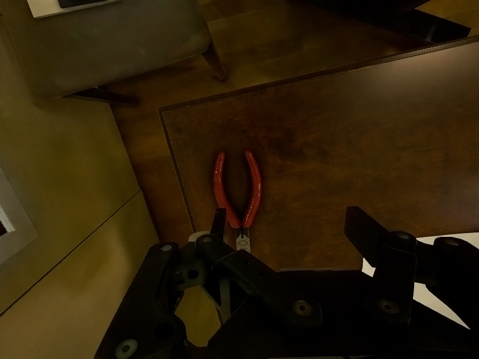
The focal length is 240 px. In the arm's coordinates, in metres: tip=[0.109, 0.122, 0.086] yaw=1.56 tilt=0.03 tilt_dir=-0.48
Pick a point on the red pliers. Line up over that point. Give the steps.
Red pliers: at (255, 194)
Spot straight below the gripper: (270, 179)
Error right in the picture ≈ -0.016 m
Error up in the picture ≈ -0.012 m
Picture right, in the arm's axes = (cos(yaw), sin(yaw)) = (cos(1.56), sin(1.56)) = (0.011, 1.000)
Picture up, in the arm's axes = (-sin(yaw), cos(yaw)) = (-1.000, 0.011)
Move = error right × picture right + error up × picture up = -0.016 × (0.011, 1.000) + (-0.012) × (-1.000, 0.011) = (0.012, -0.016) m
Target = tip + move = (0.109, 0.122) + (0.012, -0.016) = (0.121, 0.106) m
Distance to move = √(0.012² + (-0.016)²) = 0.02000 m
Already lined up (within 0.02 m)? 0.02000 ≥ 0.02, so no
